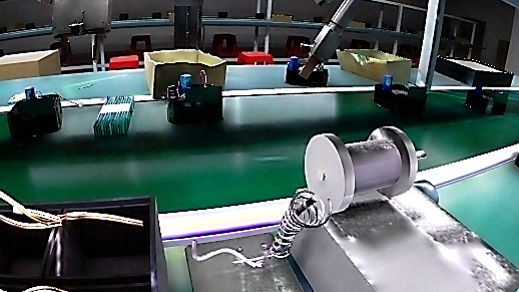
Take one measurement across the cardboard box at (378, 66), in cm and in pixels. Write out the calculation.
True size ≈ 28.7 cm
Edges: (336, 54), (410, 75)
Apparent size = √((410 - 336)² + (75 - 54)²) = 77 px
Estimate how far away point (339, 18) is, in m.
0.782
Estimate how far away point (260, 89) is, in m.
0.799
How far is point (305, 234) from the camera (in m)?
0.255
